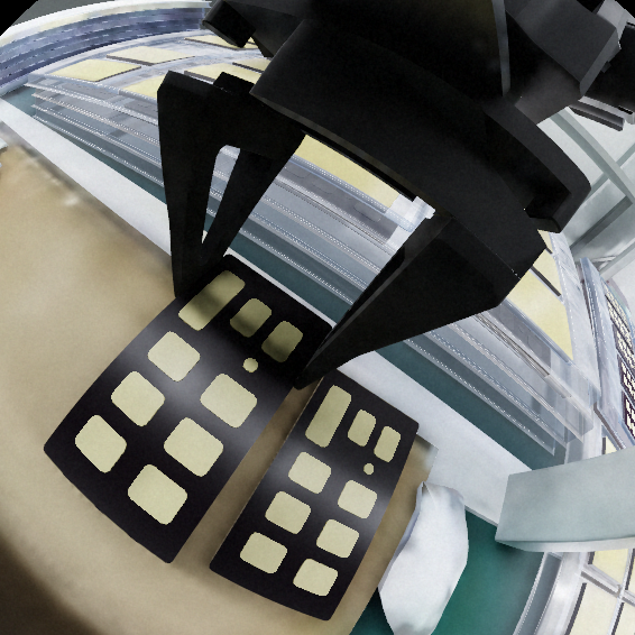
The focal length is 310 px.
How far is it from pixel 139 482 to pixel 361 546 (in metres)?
0.09

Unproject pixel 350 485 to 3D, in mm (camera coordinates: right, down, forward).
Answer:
(13, 69, 114)

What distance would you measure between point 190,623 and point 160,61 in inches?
15.93

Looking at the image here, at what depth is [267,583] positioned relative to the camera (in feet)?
0.27

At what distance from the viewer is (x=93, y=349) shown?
11.2 cm

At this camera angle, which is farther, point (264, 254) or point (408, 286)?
point (264, 254)

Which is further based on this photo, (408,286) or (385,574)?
(385,574)

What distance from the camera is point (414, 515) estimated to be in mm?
118

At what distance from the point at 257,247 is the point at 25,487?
0.18m

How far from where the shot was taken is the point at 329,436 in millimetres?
123

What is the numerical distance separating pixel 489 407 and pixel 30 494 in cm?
25.6

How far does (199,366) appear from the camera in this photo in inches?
3.77

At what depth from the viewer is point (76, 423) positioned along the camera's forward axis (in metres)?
0.07

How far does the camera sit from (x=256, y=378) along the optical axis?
10.0 centimetres

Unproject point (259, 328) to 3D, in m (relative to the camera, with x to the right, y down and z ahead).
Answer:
(-0.021, 0.004, 0.110)

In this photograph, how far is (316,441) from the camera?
12.0cm

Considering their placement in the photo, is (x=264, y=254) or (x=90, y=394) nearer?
(x=90, y=394)
